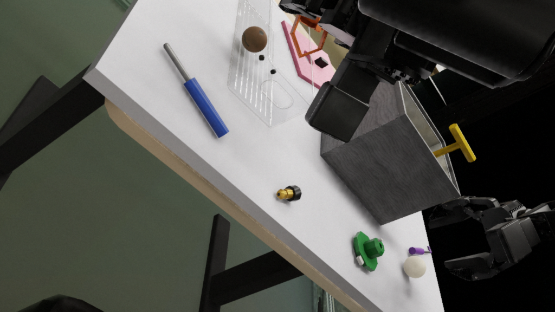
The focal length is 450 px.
The spot at column 446, row 192 is at a depth of 745 millimetres.
The table tennis ball at pixel column 414, row 267 is at a depth of 796 millimetres.
The spot at column 469, row 269 is at a depth of 769 millimetres.
